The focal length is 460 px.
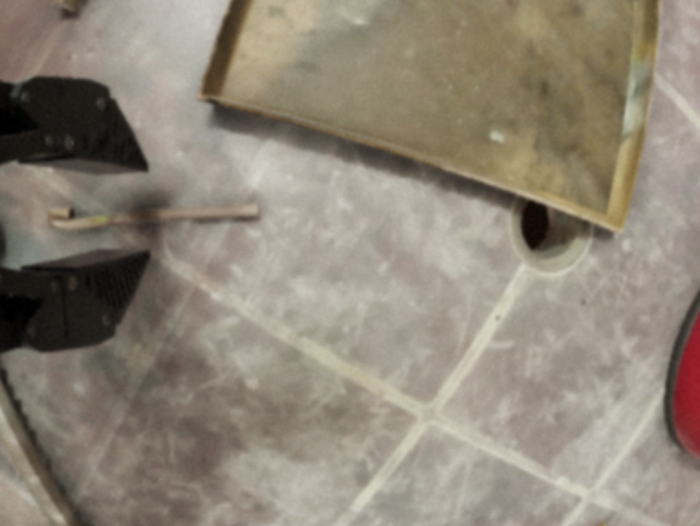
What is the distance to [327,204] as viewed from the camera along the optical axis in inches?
9.02

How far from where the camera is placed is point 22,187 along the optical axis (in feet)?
0.703

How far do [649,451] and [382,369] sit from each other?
22.2cm

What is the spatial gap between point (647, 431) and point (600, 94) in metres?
0.229

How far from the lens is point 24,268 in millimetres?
126

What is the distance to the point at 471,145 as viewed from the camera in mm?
226

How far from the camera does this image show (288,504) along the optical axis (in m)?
0.249

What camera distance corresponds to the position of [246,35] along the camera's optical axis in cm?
21.0

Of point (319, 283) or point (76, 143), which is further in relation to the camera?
point (319, 283)

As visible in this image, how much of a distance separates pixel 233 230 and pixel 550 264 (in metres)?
0.177

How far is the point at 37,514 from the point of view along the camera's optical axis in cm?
24.0

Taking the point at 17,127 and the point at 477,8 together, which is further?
the point at 477,8

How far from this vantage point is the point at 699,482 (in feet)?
0.914

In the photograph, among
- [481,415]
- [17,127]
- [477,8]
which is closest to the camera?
[17,127]

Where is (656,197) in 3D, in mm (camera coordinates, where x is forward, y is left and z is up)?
(243, -197, 38)

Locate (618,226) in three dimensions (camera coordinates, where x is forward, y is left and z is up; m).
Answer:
(0.229, -0.154, 0.019)

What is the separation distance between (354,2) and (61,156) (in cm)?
16.7
